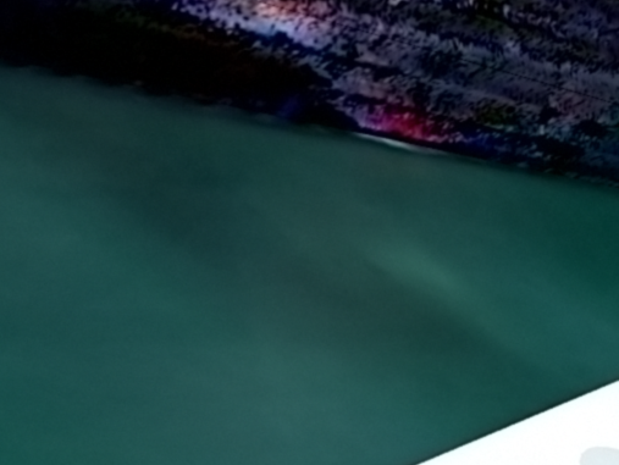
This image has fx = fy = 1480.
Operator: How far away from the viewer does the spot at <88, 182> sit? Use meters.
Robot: 0.301 m from the camera.
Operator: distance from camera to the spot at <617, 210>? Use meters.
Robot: Looks like 0.467 m.
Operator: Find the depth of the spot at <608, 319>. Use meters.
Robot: Approximately 0.377 m.
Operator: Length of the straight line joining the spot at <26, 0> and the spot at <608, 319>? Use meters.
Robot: Around 0.163 m.
